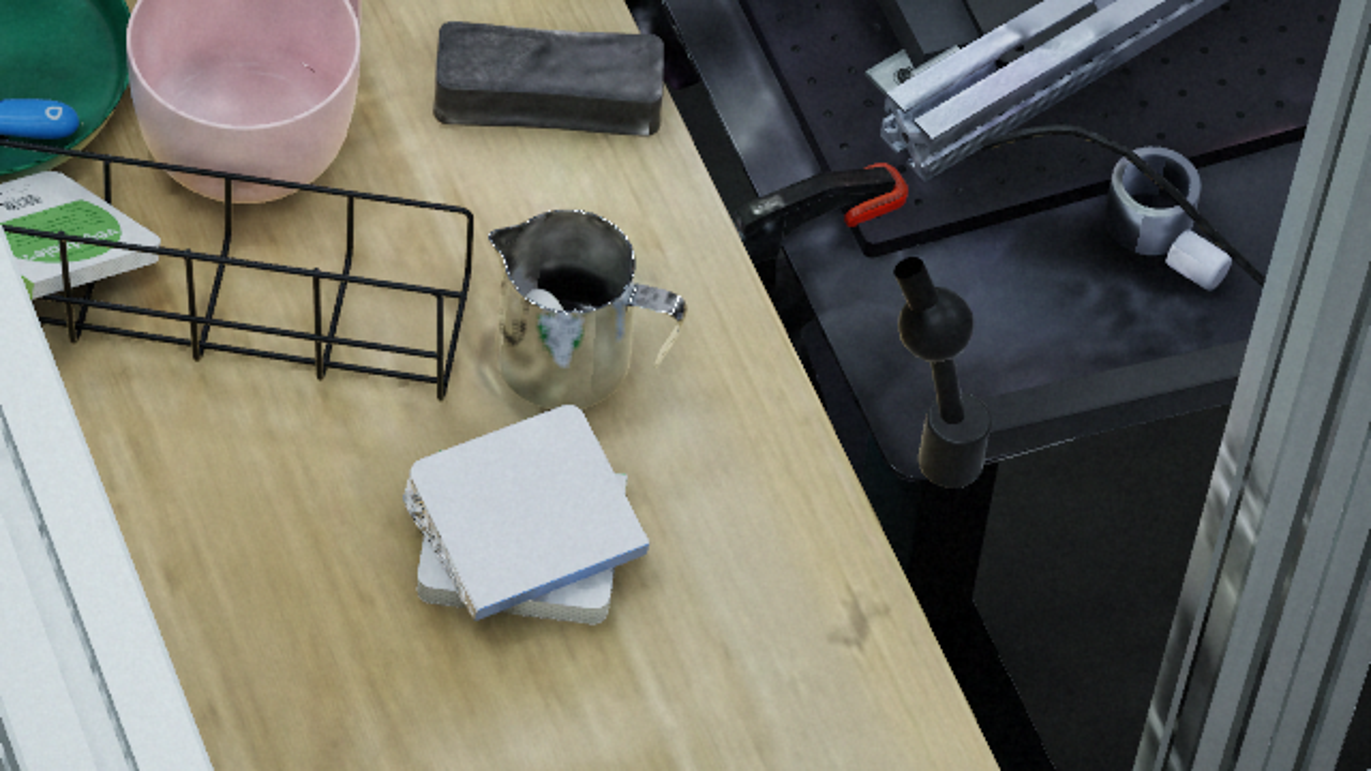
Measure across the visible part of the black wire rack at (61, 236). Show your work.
True size: about 9.7 cm
Opposite edges: (214, 351), (240, 173)
Apparent size = sqrt((240 - 214)^2 + (351 - 173)^2) = 180 px
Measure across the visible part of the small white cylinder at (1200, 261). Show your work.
True size: about 3.5 cm
Opposite edges: (1173, 244), (1225, 276)
Apparent size = sqrt((1225 - 1173)^2 + (276 - 244)^2) = 61 px
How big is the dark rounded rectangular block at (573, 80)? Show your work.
True size: about 12.7 cm
Opposite edges: (435, 71), (663, 87)
Apparent size = sqrt((663 - 435)^2 + (87 - 71)^2) = 229 px
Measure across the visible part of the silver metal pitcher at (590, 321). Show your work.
True size: about 10.6 cm
Opposite edges: (584, 210), (595, 404)
Apparent size = sqrt((595 - 584)^2 + (404 - 210)^2) = 194 px
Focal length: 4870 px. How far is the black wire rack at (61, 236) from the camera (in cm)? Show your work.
Depth = focal length * true size / apparent size = 4870 * 9.7 / 180 = 262.4 cm
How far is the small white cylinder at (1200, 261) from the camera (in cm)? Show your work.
Depth = focal length * true size / apparent size = 4870 * 3.5 / 61 = 279.4 cm
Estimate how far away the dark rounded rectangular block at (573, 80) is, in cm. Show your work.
Depth = focal length * true size / apparent size = 4870 * 12.7 / 229 = 270.1 cm
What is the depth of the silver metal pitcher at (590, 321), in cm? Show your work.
Depth = focal length * true size / apparent size = 4870 * 10.6 / 194 = 266.1 cm
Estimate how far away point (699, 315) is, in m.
2.648
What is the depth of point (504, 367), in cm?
260.1
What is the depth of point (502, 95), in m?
2.695
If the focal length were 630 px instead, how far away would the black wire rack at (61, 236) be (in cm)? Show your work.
Depth = focal length * true size / apparent size = 630 * 9.7 / 180 = 34.0 cm
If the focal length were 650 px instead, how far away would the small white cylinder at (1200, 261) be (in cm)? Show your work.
Depth = focal length * true size / apparent size = 650 * 3.5 / 61 = 37.3 cm
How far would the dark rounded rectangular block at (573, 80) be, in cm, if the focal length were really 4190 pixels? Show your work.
Depth = focal length * true size / apparent size = 4190 * 12.7 / 229 = 232.4 cm
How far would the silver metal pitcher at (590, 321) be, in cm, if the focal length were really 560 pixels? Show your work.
Depth = focal length * true size / apparent size = 560 * 10.6 / 194 = 30.6 cm
